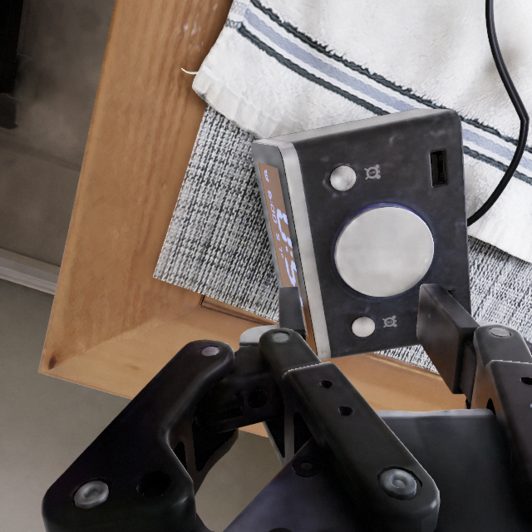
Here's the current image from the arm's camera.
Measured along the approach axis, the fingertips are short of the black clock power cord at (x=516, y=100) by 59 millimeters.
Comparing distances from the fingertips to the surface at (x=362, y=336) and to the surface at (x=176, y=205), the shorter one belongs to the surface at (x=362, y=336).
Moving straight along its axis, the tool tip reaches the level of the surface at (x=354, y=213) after 24 millimeters.
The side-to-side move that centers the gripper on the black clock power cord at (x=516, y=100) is 75 millimeters right.
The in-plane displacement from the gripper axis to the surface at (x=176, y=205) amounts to 83 millimeters left and 19 millimeters up.
